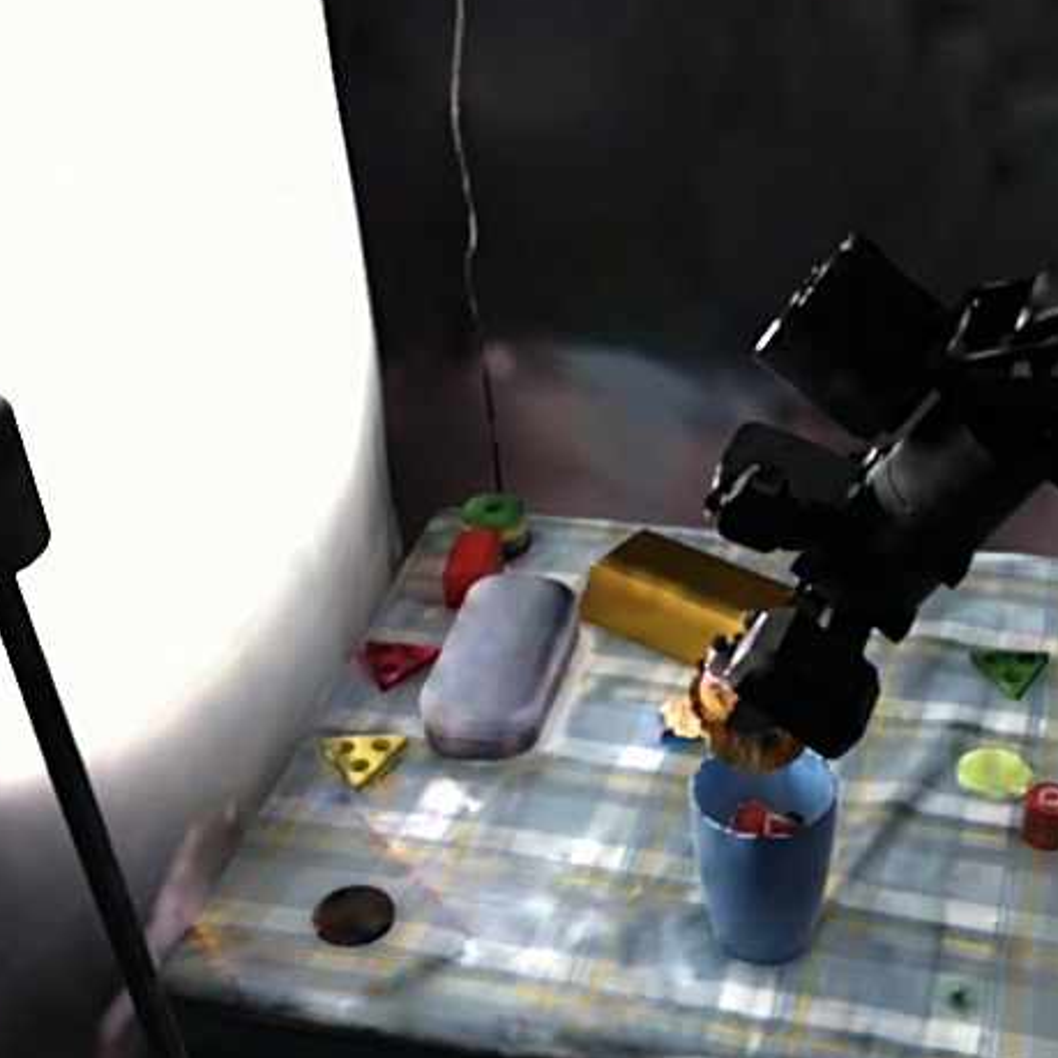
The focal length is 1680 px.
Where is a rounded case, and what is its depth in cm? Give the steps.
Location: (522, 637)
Edges: (444, 644), (557, 693)
Apparent size = √((557 − 444)² + (693 − 644)²) = 123 px
True size ≈ 7.9 cm
Distance from the camera = focal length × true size / apparent size = 1680 × 7.9 / 123 = 107.9 cm
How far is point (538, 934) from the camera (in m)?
0.929
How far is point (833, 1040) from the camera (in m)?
0.870
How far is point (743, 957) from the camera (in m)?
0.907
